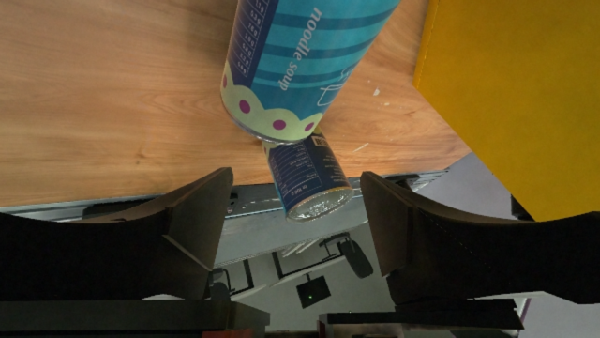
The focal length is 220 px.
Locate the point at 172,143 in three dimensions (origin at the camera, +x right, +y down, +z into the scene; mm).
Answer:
(-142, -29, 242)

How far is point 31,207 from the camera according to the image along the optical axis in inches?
9.79

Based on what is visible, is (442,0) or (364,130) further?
(364,130)

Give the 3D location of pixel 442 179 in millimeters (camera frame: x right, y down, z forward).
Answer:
(569, 43, 862)

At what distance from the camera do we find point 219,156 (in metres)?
0.289

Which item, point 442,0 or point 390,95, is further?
point 390,95

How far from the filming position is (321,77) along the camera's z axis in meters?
0.126

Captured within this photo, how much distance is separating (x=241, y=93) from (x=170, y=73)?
3.29 inches

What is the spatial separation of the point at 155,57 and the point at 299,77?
122mm

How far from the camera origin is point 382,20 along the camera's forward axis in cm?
11.4

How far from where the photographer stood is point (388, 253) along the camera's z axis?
0.363ft

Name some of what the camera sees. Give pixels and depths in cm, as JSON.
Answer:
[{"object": "blue soup can", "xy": [304, 182], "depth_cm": 22.6}]

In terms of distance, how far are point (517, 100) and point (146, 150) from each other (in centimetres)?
34.5

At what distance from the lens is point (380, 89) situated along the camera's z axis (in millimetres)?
289

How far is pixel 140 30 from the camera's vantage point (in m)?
0.148

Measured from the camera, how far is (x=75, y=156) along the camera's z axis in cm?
21.2

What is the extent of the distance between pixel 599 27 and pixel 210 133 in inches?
11.47

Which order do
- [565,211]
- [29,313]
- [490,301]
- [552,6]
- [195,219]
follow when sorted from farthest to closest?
1. [565,211]
2. [552,6]
3. [195,219]
4. [490,301]
5. [29,313]
